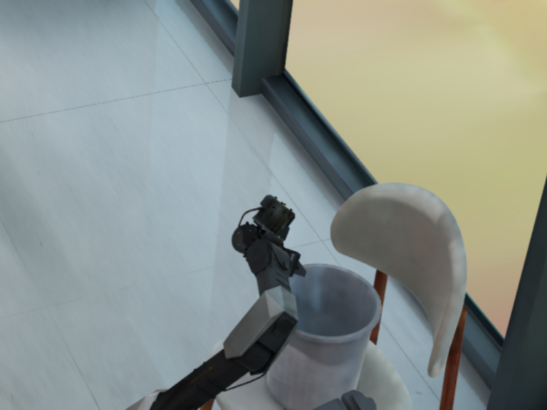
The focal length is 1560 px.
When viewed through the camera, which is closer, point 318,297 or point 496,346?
point 318,297

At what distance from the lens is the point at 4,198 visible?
14.196ft

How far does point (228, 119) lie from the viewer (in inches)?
185.79

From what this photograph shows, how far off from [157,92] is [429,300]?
183.5 centimetres

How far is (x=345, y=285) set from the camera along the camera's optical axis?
3.199 m

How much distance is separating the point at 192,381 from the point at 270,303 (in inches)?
8.24

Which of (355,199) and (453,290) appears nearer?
(453,290)

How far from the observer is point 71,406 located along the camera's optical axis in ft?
12.292

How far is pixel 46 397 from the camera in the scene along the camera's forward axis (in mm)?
3761

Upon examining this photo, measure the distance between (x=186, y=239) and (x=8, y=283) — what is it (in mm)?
508

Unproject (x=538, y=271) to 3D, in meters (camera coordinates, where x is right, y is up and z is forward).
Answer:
(0.589, -0.148, 3.464)

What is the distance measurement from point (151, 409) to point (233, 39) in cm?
225.4

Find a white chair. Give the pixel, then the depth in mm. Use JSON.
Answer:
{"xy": [369, 219], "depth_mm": 3255}

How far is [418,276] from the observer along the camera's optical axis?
321.7cm

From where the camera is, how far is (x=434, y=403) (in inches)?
152.30

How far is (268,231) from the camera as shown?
9.692ft

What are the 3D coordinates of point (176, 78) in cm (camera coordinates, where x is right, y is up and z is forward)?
(-30.3, 39.3, 486.3)

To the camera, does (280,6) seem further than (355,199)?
Yes
